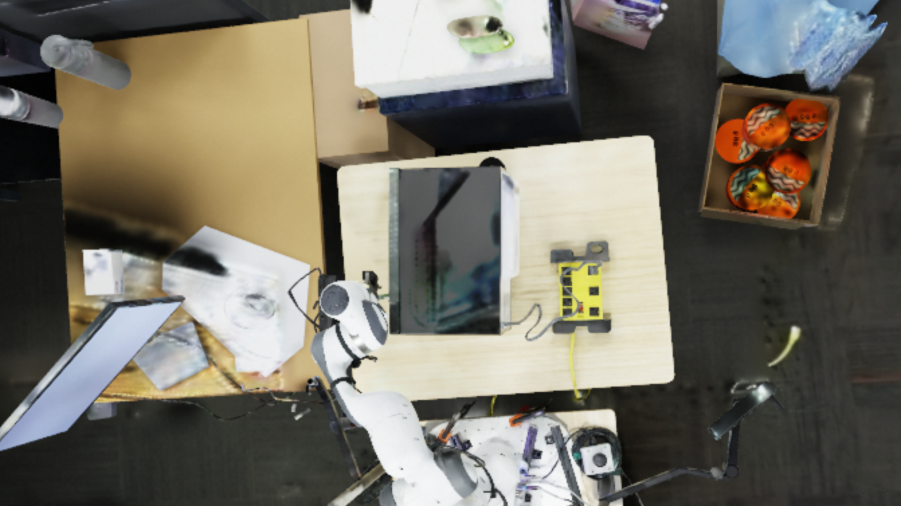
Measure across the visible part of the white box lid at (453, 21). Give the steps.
Actual span ≈ 53.7 cm
Endpoints: (351, 33), (549, 10)
Apparent span = √((549 − 351)² + (33 − 10)²) = 199 px
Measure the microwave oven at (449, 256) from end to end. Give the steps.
Actual span ≈ 43.1 cm
Endpoints: (449, 168), (449, 335)
Apparent span = 335 − 168 = 167 px
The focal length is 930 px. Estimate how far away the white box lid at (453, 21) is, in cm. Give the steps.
Depth = focal length × actual span ÷ apparent span = 930 × 53.7 ÷ 199 = 251.0 cm
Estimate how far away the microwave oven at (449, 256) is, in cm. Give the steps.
Depth = focal length × actual span ÷ apparent span = 930 × 43.1 ÷ 167 = 240.0 cm
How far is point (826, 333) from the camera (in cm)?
331.0
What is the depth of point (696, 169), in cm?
338.3
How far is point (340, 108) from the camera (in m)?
2.829
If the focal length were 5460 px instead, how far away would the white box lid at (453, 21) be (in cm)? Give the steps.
Depth = focal length × actual span ÷ apparent span = 5460 × 53.7 ÷ 199 = 1473.4 cm
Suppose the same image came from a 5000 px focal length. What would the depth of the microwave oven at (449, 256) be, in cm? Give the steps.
Depth = focal length × actual span ÷ apparent span = 5000 × 43.1 ÷ 167 = 1290.4 cm
